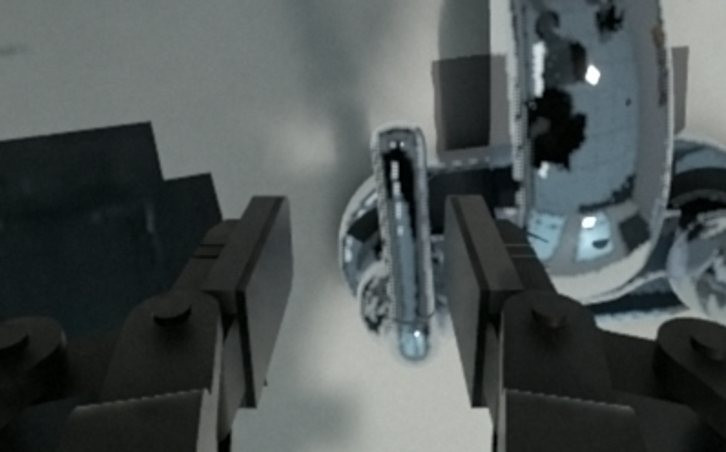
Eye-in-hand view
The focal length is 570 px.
Q: Who's closer to the camera, the surface at (95, 312) or the chrome faucet at (602, 121)?
A: chrome faucet at (602, 121)
Q: What's the z-distance of the surface at (394, 383) from the camera, in mm?
A: 237
Q: Would you say the surface at (223, 71) lies more than 400 millimeters from where the camera is? Yes or no?
A: No.
